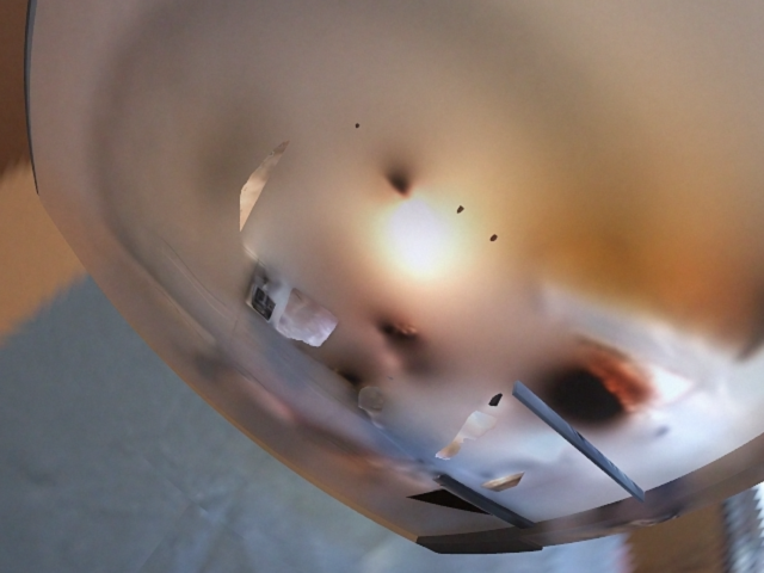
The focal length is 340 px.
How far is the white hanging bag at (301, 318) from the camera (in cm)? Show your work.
Real size: about 14.1 cm
Edge pixels: (285, 307), (327, 337)
Size in the image = sqrt((327 - 285)^2 + (337 - 307)^2) = 52 px
Distance from the camera = focal length * real size / size in the image = 340 * 14.1 / 52 = 92.2 cm
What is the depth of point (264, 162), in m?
0.68
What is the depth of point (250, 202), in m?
0.76
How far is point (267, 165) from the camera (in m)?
0.68
